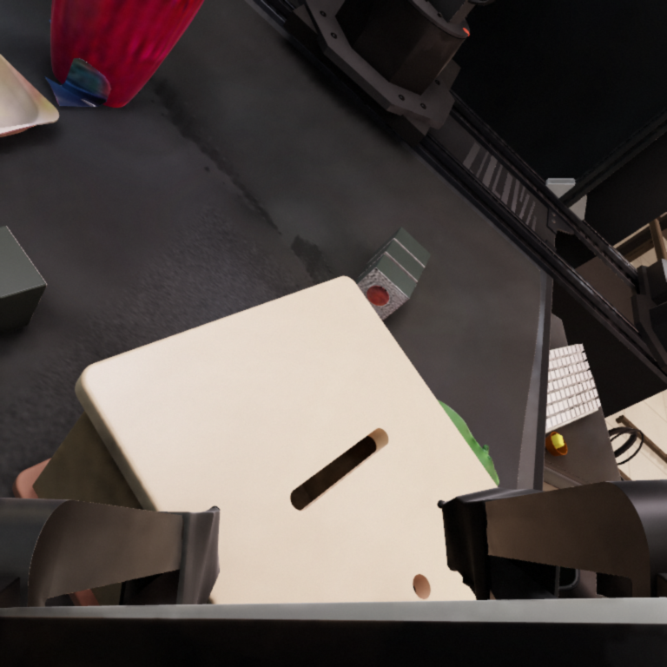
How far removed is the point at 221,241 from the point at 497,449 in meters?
0.271

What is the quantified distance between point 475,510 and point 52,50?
0.402m

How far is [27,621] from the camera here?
19 mm

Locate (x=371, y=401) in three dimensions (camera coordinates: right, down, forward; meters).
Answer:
(0.016, 0.030, 0.255)

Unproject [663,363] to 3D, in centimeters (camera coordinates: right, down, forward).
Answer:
(40.8, 3.7, 72.6)

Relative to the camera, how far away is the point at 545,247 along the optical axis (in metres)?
0.718

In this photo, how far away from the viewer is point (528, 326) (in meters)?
0.617

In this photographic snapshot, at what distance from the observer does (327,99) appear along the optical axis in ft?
2.012

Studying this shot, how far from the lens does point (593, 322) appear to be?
1915mm

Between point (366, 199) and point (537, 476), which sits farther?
point (366, 199)

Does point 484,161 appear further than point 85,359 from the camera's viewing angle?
Yes

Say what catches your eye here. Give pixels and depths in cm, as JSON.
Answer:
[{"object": "grey-green block", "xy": [400, 233], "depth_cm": 48.5}]

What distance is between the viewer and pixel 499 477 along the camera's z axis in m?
0.458

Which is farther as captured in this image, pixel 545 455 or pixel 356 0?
pixel 545 455

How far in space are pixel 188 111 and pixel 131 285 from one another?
0.188 m

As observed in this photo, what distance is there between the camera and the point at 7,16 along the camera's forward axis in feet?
1.308

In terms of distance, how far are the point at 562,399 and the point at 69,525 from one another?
1.101m

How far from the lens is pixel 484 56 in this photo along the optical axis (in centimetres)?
82.3
